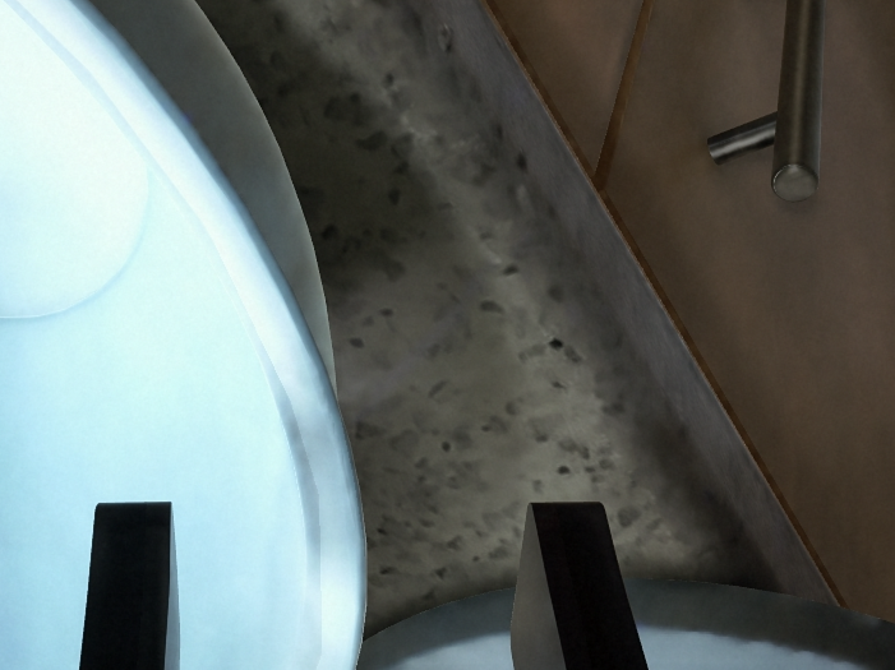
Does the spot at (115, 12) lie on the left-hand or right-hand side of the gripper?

left

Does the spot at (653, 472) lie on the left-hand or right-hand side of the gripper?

right

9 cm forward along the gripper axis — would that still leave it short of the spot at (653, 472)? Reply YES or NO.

NO

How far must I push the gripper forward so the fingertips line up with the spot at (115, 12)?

2 cm

